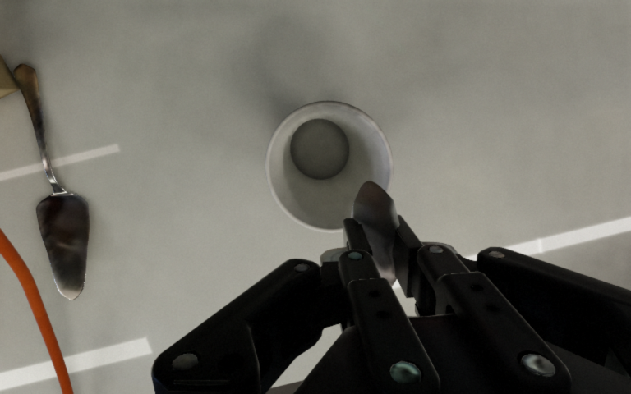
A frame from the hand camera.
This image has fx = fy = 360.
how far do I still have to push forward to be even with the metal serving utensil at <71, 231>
roughly 17.5 cm

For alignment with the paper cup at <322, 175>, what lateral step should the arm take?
1.3 cm to the left

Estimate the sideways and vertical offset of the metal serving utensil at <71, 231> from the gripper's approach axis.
25.8 cm to the left, then 6.8 cm down

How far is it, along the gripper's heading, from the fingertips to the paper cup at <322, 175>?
roughly 18.8 cm

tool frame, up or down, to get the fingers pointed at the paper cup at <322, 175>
down

